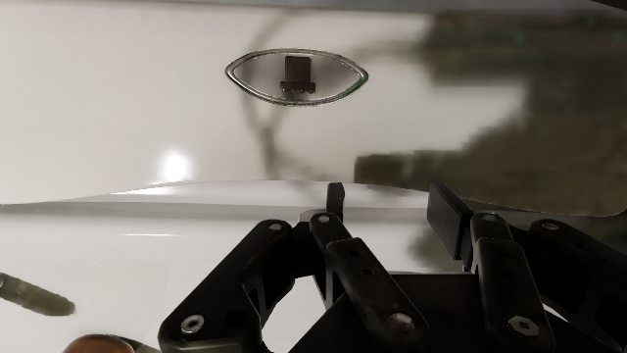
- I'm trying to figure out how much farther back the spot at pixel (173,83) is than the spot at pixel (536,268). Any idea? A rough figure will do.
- Approximately 10 cm.
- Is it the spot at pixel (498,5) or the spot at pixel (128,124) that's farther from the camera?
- The spot at pixel (498,5).
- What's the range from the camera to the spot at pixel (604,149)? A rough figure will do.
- Approximately 22 cm.
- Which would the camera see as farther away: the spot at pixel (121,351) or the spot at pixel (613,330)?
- The spot at pixel (121,351).
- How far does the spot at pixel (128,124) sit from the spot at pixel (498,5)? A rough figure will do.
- Approximately 30 cm.
